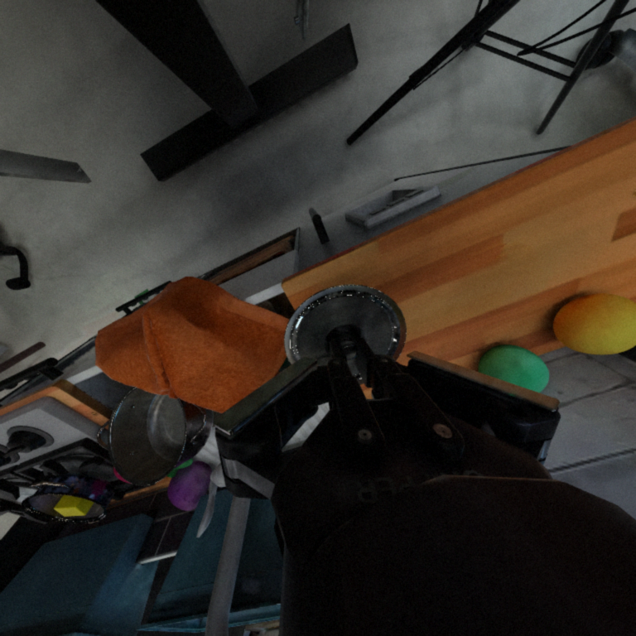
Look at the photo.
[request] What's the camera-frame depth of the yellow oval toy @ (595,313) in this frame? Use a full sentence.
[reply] The distance from the camera to the yellow oval toy @ (595,313) is 21.6 cm.
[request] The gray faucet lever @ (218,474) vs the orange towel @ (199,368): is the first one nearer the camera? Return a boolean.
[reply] false
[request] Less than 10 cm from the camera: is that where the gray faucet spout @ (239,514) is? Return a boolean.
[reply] false
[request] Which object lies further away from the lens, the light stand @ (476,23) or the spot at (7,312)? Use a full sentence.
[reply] Of the pair the light stand @ (476,23) and the spot at (7,312), the one farther out is the spot at (7,312).
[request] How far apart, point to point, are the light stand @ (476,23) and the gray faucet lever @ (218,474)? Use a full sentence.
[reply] As the crow flies, the light stand @ (476,23) to the gray faucet lever @ (218,474) is 81.7 cm.
